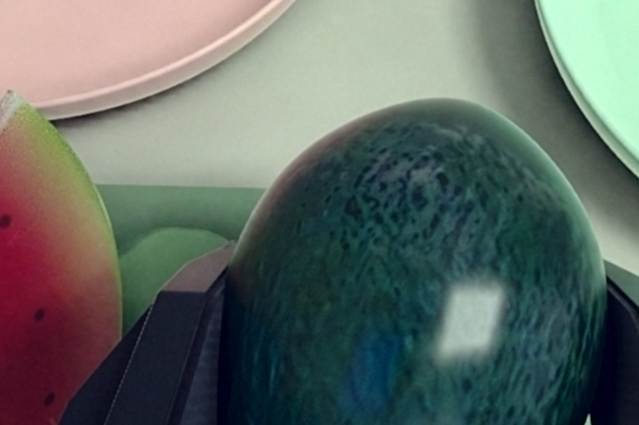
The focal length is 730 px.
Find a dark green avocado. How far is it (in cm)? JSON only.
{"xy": [360, 389], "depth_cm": 8.4}
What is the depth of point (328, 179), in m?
0.092
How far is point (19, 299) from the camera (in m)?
0.134
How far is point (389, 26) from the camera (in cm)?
22.0
